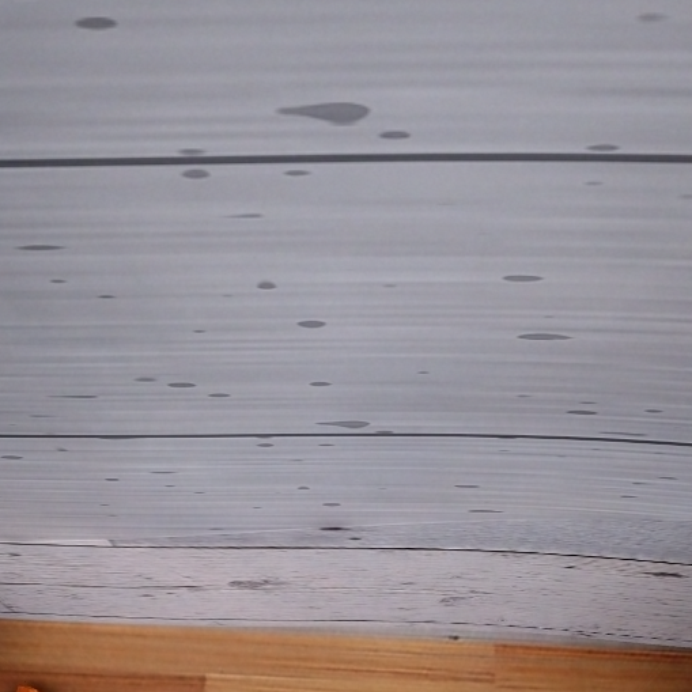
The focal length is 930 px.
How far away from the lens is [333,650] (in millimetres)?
392

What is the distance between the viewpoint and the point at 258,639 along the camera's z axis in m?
0.394

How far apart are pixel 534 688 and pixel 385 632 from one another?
65mm

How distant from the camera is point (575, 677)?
384 millimetres

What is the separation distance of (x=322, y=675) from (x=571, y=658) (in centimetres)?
10.3

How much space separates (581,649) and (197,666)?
160mm

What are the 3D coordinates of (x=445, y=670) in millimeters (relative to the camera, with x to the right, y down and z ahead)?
(41, 135, 387)

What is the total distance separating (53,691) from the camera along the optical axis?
386 mm

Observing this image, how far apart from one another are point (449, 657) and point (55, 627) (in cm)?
16.8

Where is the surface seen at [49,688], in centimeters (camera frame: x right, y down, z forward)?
(-12.3, 14.3, 38.7)

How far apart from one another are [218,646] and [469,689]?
10.6cm

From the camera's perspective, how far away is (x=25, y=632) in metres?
0.398

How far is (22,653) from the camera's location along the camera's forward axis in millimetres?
394

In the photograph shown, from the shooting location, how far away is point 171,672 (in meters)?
0.389

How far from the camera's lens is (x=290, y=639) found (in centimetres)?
39.4

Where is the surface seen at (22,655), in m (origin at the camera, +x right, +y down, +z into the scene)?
(-0.137, 0.131, 0.393)

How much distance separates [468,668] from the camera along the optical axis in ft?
1.270

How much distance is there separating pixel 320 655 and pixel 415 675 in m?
0.040
